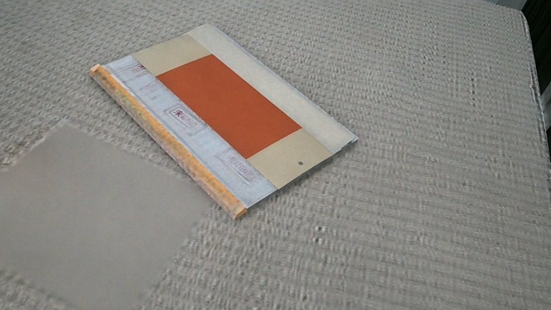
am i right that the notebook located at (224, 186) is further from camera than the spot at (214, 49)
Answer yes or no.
no
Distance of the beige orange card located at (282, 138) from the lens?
That's 47.0 centimeters.
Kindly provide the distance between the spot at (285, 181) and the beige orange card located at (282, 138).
Straight line: 4.9 centimeters.
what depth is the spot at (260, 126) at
It's 47.6 centimeters away.
